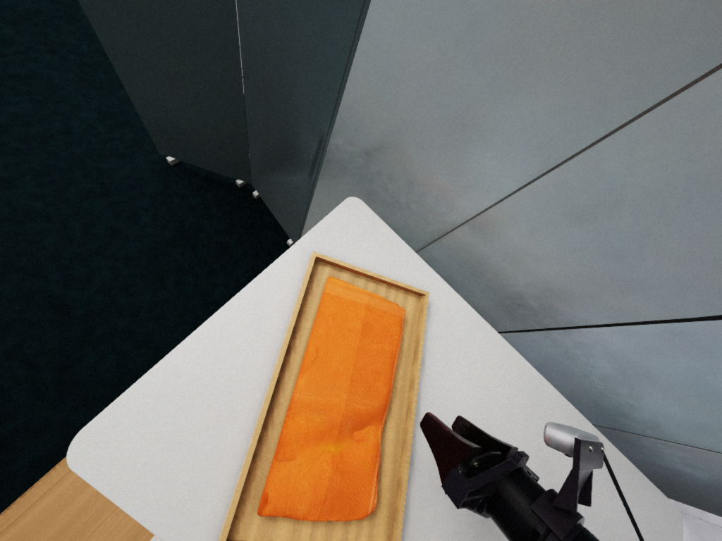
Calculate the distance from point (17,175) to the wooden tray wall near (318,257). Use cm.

136.1

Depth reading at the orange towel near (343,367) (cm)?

41.5

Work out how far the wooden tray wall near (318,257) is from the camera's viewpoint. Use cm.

46.7

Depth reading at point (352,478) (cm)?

37.3

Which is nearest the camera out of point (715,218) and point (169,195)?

point (715,218)

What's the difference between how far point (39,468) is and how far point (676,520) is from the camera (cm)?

12.5

